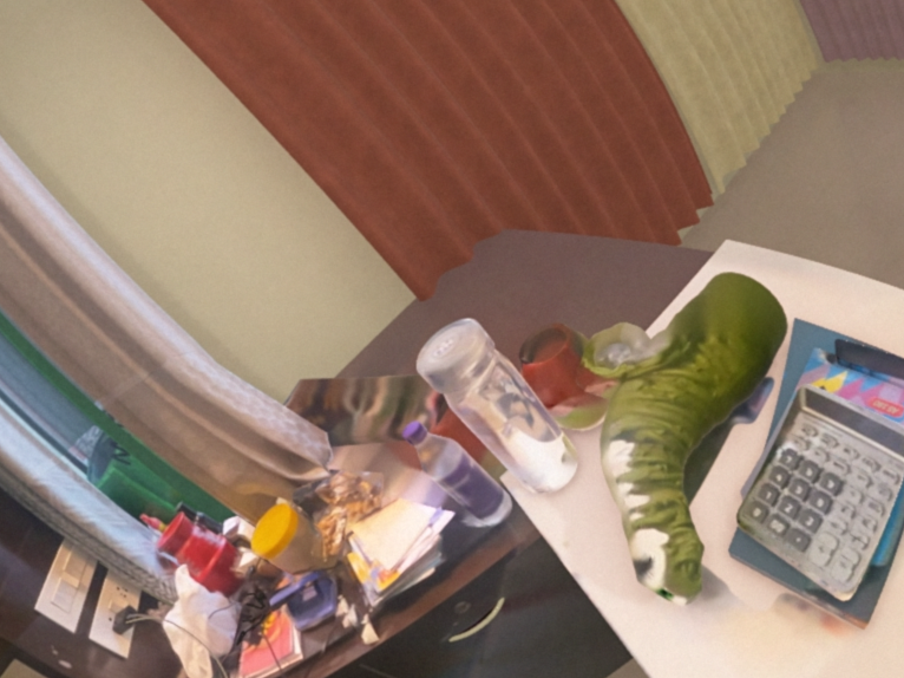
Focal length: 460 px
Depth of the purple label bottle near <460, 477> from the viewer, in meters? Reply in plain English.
Roughly 0.577 metres from the viewpoint.

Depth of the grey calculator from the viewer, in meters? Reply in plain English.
Roughly 0.278 metres from the viewpoint.

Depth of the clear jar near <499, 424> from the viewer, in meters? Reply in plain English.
Roughly 0.500 metres from the viewpoint.

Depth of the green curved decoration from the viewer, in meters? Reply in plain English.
Roughly 0.409 metres from the viewpoint.

